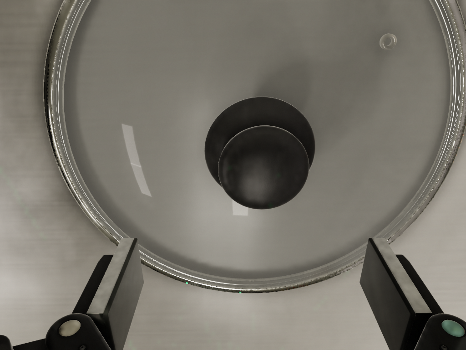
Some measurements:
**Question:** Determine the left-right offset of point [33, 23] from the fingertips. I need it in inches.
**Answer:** About 4.5 in left.

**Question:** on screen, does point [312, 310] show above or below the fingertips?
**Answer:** Point [312, 310] appears below the fingertips in the 2D image.

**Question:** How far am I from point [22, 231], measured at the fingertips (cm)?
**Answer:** Estimated at 18.3 cm.

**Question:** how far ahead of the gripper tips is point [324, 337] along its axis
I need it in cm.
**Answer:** It's 8.5 cm.

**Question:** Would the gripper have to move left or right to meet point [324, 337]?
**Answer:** I'd say right.

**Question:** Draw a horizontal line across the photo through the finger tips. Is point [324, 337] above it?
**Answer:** Nope.

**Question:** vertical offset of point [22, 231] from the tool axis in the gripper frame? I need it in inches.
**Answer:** Move 2.2 in down.

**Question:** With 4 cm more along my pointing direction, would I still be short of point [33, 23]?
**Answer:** Yep

